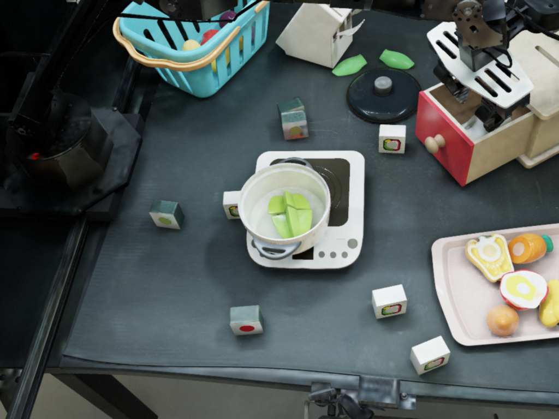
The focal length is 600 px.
Input: What's the camera's distance to the green chunk at pixel [287, 220]? (in inches)
Output: 29.6 inches.
Input: The surface at [390, 385] and the black round pot lid at pixel [390, 98]: which is further from the camera?
Output: The black round pot lid at pixel [390, 98].
Input: the camera and the surface at [213, 84] less than 20 inches apart?
Output: No.
Input: Looking at this photo, what's the depth of the surface at [230, 311]? (in inches)
Output: 28.7 inches.
Input: Guess how far the surface at [144, 90] is from the lens. (in inches)
Output: 40.2 inches.
